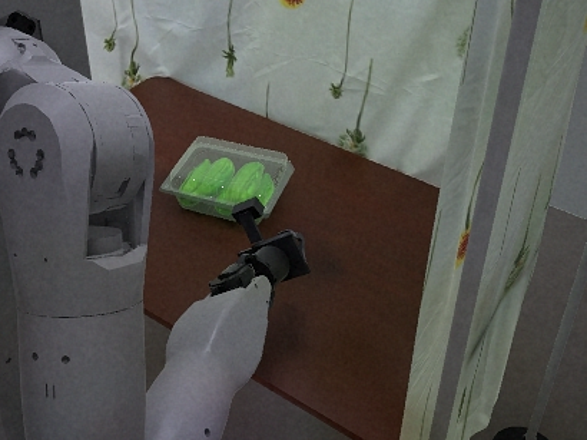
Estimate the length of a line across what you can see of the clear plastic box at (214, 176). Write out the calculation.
Physical span ≈ 21.2 cm
Opposite edges: (174, 166), (281, 193)
Apparent span = √((281 - 174)² + (193 - 166)²) = 110 px
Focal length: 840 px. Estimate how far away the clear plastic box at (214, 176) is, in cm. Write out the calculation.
Depth = focal length · physical span / apparent span = 840 · 21.2 / 110 = 161.9 cm
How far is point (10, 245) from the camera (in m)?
0.734
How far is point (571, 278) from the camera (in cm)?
250.8
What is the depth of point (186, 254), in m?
1.564
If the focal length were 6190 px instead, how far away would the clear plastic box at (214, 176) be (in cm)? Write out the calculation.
Depth = focal length · physical span / apparent span = 6190 · 21.2 / 110 = 1193.0 cm
